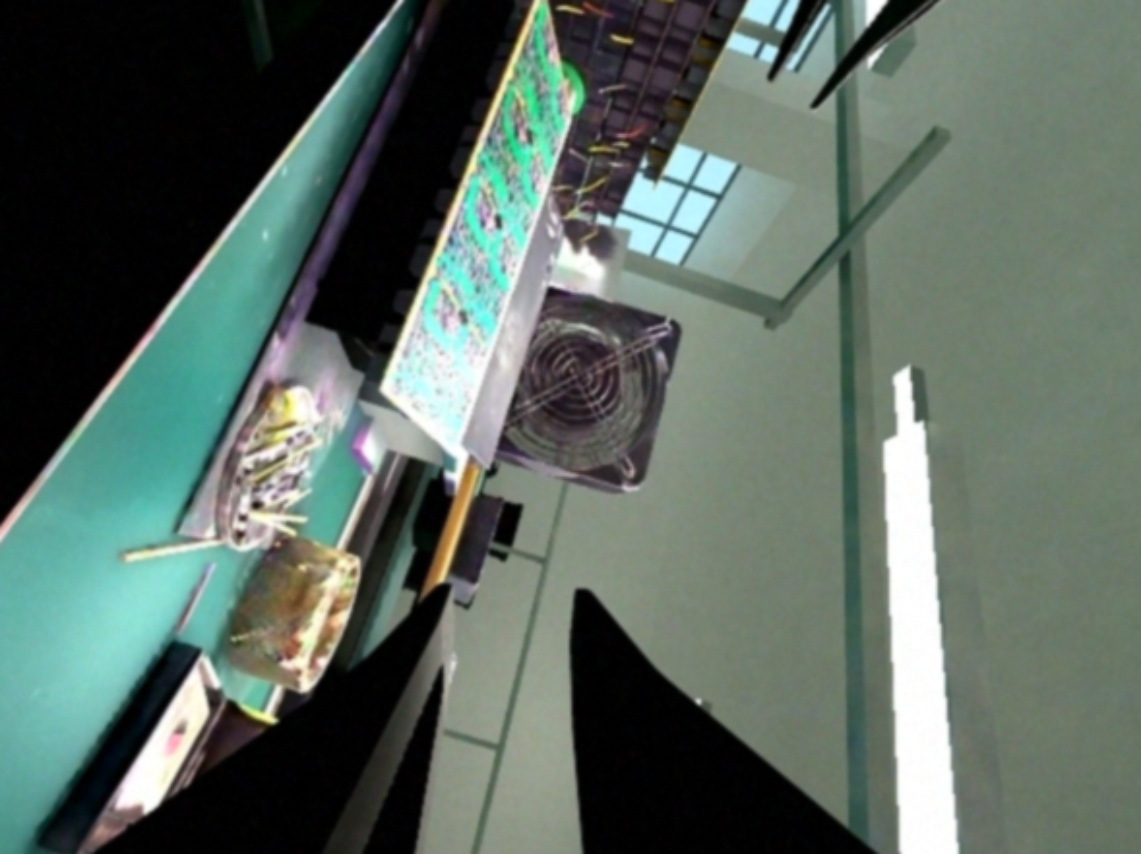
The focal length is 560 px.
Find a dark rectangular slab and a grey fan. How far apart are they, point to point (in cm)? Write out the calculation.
Dark rectangular slab: at (446, 90), depth: about 33.9 cm
Grey fan: at (593, 397), depth: about 53.3 cm
Difference in the image plane: about 20.3 cm
Depth difference = 53.3 - 33.9 = 19.4 cm
Distance = sqrt(difference in the image plane^2 + depth difference^2) = sqrt(20.3^2 + 19.4^2) = 28.1 cm
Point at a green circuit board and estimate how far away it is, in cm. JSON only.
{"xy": [494, 243], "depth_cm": 36.2}
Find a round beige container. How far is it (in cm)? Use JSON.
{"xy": [277, 612], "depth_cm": 34.9}
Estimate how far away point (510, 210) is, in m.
0.374
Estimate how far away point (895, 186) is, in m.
1.136
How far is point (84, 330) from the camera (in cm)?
18.7
